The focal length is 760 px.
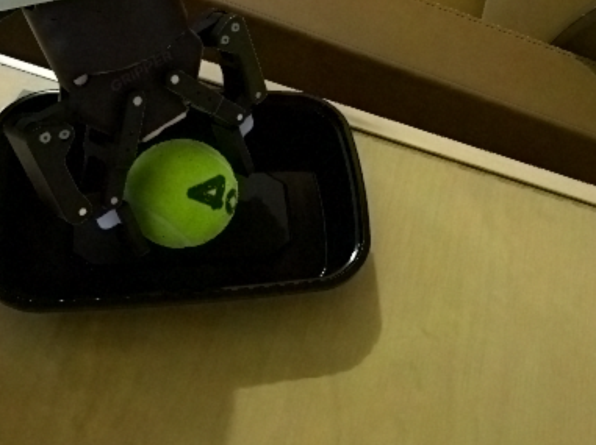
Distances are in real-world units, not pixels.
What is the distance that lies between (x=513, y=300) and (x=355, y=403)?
0.135 meters

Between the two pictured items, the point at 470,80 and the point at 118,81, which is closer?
the point at 118,81

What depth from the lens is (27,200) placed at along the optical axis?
50.4cm

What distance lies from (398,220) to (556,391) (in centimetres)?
15.7

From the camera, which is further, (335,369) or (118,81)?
(335,369)

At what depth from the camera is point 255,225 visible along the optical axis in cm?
51.4

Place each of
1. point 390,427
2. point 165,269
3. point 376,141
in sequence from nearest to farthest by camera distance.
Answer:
point 390,427, point 165,269, point 376,141

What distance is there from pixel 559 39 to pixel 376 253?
1.106 ft

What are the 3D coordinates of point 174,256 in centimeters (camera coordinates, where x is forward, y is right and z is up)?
(49.6, -7.6, -2.1)

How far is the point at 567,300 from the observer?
0.521 m

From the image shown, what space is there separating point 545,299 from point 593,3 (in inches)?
12.38

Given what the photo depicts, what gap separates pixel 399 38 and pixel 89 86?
34.8cm

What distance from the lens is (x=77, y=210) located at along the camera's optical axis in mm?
419

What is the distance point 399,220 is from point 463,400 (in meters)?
0.132

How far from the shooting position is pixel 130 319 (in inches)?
18.82

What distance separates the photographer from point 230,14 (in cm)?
44.7

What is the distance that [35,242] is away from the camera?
49.3 cm

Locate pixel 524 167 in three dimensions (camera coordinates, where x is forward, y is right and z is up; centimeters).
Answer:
(56.9, 17.6, 4.2)

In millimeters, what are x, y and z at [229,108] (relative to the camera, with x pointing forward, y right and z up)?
(464, -41, 69)

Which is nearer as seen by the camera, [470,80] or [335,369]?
[335,369]

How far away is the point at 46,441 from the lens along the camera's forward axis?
0.440 m

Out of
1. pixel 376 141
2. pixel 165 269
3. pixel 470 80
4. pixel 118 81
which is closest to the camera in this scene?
pixel 118 81

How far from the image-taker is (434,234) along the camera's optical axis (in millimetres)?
534
